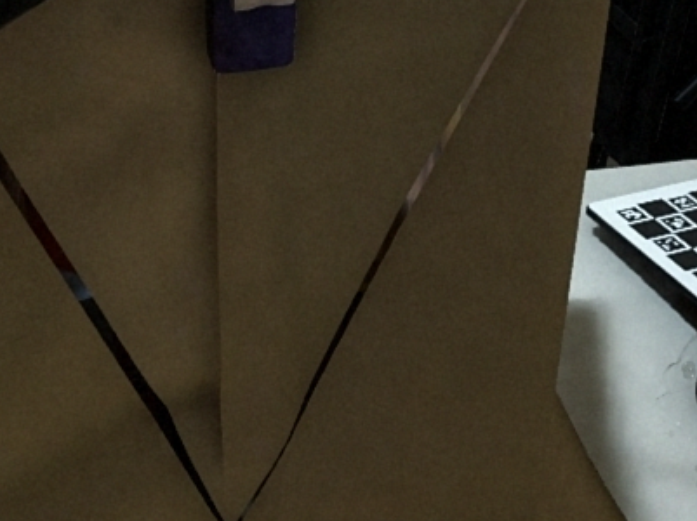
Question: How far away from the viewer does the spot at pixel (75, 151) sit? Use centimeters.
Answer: 36.6

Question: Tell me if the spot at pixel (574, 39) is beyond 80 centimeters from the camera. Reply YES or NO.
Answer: NO

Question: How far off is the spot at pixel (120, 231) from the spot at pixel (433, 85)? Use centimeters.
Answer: 10.0

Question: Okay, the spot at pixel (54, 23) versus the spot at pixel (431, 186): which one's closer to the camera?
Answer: spot at pixel (54, 23)

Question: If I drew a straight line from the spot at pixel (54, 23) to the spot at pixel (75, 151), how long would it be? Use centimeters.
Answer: 4.5

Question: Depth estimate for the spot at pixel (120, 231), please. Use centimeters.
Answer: 38.9

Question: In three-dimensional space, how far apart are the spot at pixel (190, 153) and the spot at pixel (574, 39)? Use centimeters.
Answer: 11.2

